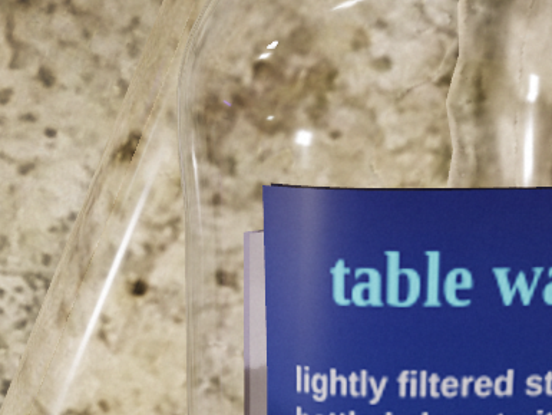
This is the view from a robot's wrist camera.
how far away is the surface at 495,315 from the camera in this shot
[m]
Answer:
0.115 m
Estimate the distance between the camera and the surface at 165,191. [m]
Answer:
0.276 m
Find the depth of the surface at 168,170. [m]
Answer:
0.275 m
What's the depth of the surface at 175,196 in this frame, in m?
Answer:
0.276 m
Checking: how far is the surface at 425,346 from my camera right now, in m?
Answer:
0.115 m
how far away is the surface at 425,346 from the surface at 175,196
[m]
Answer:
0.166 m
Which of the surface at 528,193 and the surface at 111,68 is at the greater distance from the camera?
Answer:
The surface at 111,68
